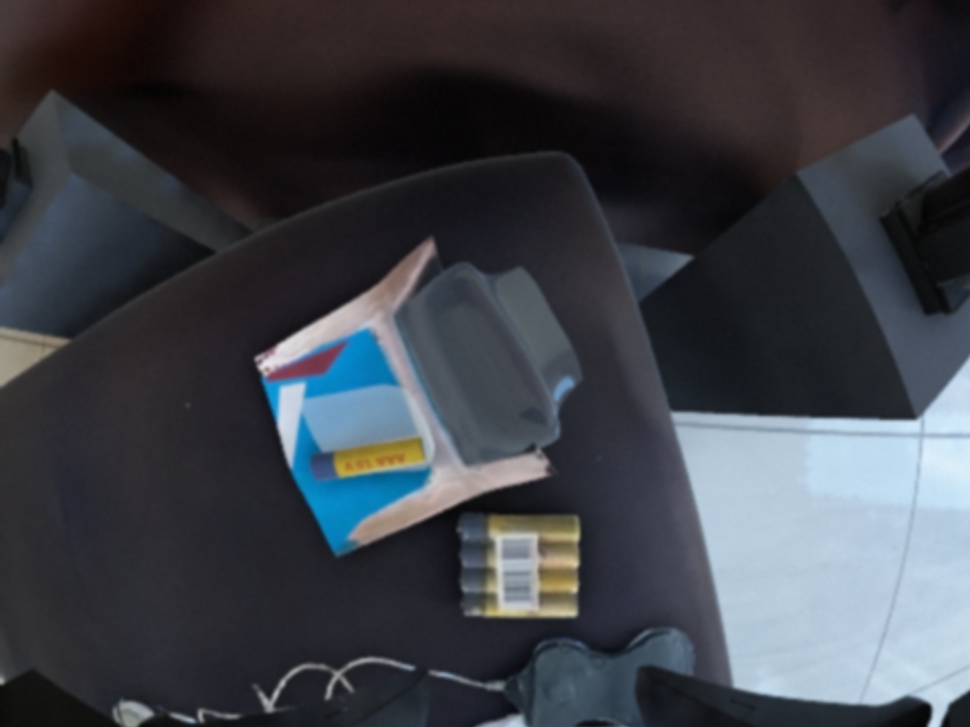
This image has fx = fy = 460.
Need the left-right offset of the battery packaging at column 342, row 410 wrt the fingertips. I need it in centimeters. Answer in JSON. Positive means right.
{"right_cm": -6.9}
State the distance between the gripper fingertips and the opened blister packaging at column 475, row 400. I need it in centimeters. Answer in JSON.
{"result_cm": 8.5}
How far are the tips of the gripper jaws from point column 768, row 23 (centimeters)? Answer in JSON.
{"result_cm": 44.1}
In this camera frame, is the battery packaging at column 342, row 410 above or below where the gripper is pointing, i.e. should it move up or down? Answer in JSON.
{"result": "up"}
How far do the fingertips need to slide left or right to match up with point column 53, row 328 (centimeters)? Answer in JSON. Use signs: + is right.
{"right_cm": -38.9}
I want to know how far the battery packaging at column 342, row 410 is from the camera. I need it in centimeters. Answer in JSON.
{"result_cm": 16.2}
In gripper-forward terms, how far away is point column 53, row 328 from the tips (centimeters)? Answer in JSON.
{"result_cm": 13.1}
